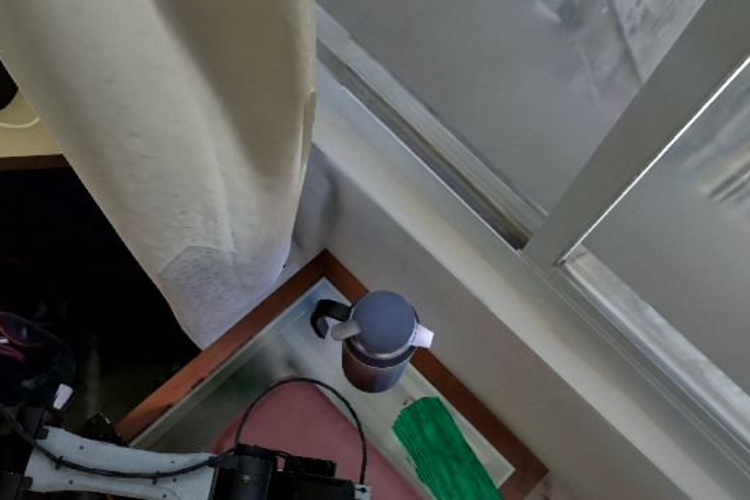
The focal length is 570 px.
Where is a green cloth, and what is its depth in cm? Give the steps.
Position in the image: (445, 473)
Endpoints: (417, 475), (467, 443)
Size in the image = √((467 - 417)² + (475 - 443)²) = 59 px
True size ≈ 10.7 cm
Distance = focal length × true size / size in the image = 570 × 10.7 / 59 = 103.4 cm
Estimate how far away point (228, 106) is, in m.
0.530
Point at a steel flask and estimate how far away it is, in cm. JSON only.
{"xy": [364, 378], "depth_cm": 95.4}
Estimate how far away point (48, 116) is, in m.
0.477
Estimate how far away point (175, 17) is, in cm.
42.6
